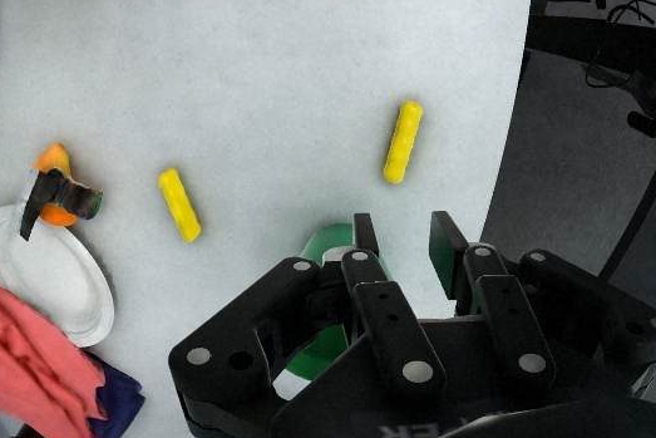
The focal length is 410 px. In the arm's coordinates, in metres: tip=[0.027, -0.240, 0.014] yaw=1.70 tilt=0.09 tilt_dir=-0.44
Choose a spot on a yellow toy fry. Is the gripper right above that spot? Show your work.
Yellow toy fry: at (191, 226)
Going straight down, the gripper lands at: (384, 161)
Offset right in the image ≈ -0.130 m
Offset up in the image ≈ -0.045 m
Image right, in the arm's axes = (cos(yaw), sin(yaw)) = (cos(1.70), sin(1.70)) = (-0.129, 0.992)
Image up, in the arm's axes = (-sin(yaw), cos(yaw)) = (-0.992, -0.129)
Move = offset right · image right + offset up · image up = -0.130 · (-0.129, 0.992) + (-0.045) · (-0.992, -0.129) = (0.061, -0.123) m
Target = tip + move = (0.027, -0.240) + (0.061, -0.123) = (0.088, -0.363) m
Length of the move = √(0.061² + (-0.123)²) = 0.137 m
Lined up (within 0.02 m)? 0.137 ≥ 0.02, so no
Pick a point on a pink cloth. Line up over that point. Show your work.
Pink cloth: at (29, 359)
Going straight down, the gripper lands at: (384, 161)
Offset right in the image ≈ -0.337 m
Offset up in the image ≈ -0.194 m
Image right, in the arm's axes = (cos(yaw), sin(yaw)) = (cos(1.70), sin(1.70)) = (-0.129, 0.992)
Image up, in the arm's axes = (-sin(yaw), cos(yaw)) = (-0.992, -0.129)
Move = offset right · image right + offset up · image up = -0.337 · (-0.129, 0.992) + (-0.194) · (-0.992, -0.129) = (0.236, -0.309) m
Target = tip + move = (0.027, -0.240) + (0.236, -0.309) = (0.263, -0.549) m
Length of the move = √(0.236² + (-0.309)²) = 0.389 m
Lined up before moving (within 0.02 m)? 0.389 ≥ 0.02, so no
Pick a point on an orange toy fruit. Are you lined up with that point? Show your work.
Orange toy fruit: at (52, 187)
Going straight down, the gripper lands at: (384, 161)
Offset right in the image ≈ -0.211 m
Offset up in the image ≈ 0.001 m
Image right, in the arm's axes = (cos(yaw), sin(yaw)) = (cos(1.70), sin(1.70)) = (-0.129, 0.992)
Image up, in the arm's axes = (-sin(yaw), cos(yaw)) = (-0.992, -0.129)
Move = offset right · image right + offset up · image up = -0.211 · (-0.129, 0.992) + 0.001 · (-0.992, -0.129) = (0.026, -0.209) m
Target = tip + move = (0.027, -0.240) + (0.026, -0.209) = (0.053, -0.449) m
Length of the move = √(0.026² + (-0.209)²) = 0.211 m
Lined up (within 0.02 m)? 0.211 ≥ 0.02, so no
